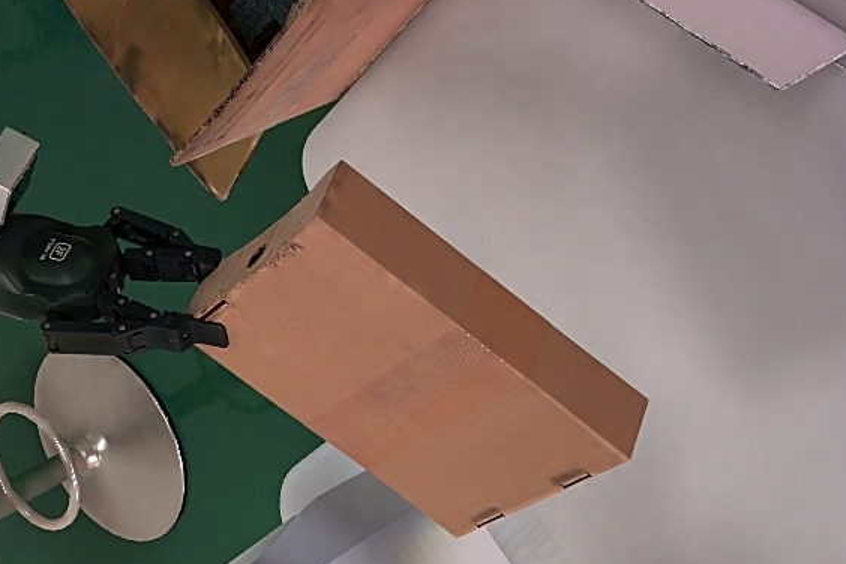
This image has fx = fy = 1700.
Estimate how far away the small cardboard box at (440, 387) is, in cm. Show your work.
Real span ≈ 25.2 cm
Edge pixels: (252, 240), (568, 487)
Apparent span = √((568 - 252)² + (487 - 240)²) = 401 px
Distance = focal length × real span / apparent span = 1700 × 25.2 / 401 = 106.8 cm
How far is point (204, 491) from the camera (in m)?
2.886
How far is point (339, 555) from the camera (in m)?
1.910
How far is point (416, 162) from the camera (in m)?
1.442
